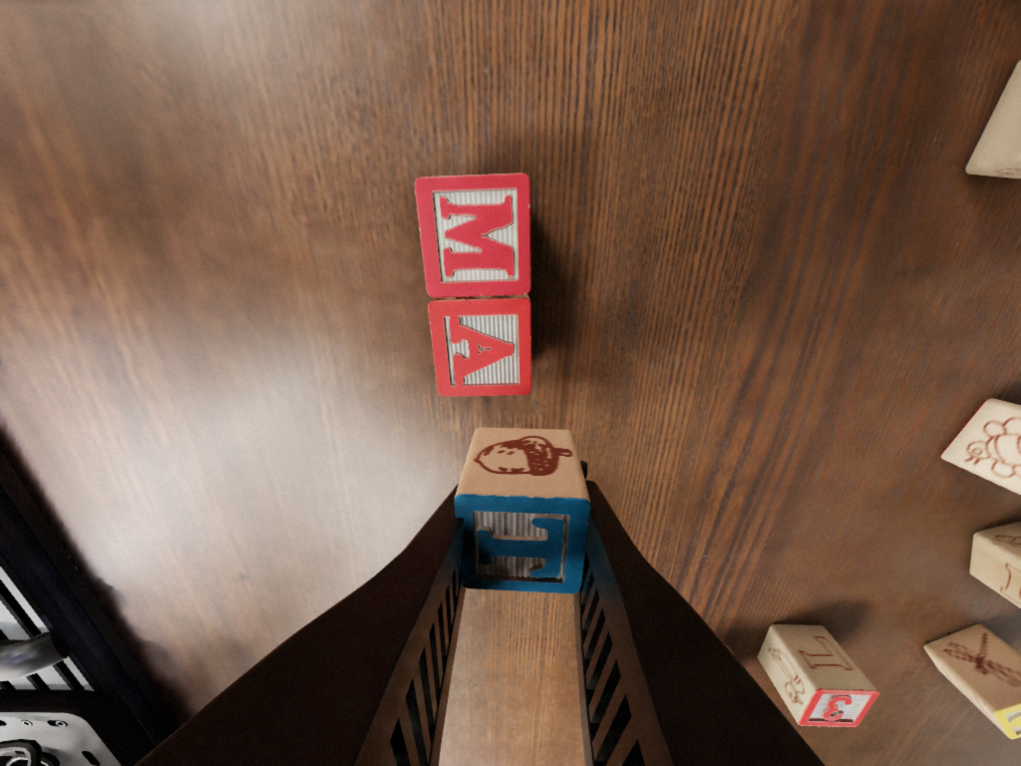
grip width for the letter block seen at 531,499 (inches) = 1.2
more distant of the wooden block seen at 812,667 / the letter block seen at 531,499 = wooden block
range the letter block seen at 531,499 to the wooden block seen at 812,667 (inches) = 8.1
